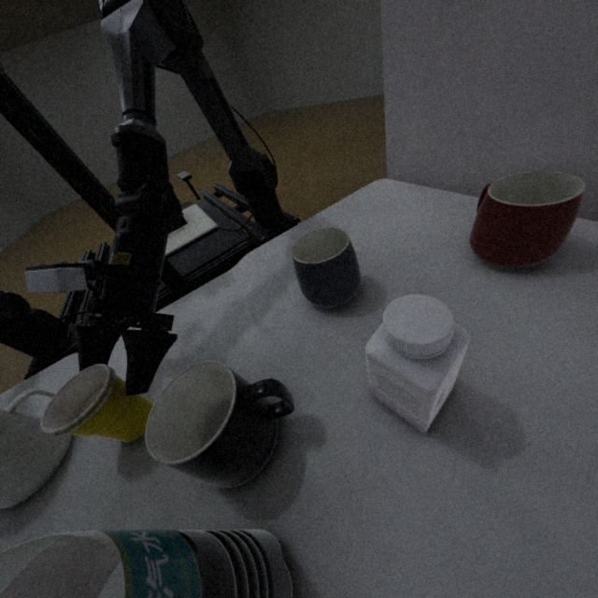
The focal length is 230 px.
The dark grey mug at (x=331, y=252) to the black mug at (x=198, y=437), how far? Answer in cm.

29.7 centimeters

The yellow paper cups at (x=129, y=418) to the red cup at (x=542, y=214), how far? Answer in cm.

50.4 centimeters

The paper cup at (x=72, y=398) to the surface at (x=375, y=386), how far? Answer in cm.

34.1 centimeters

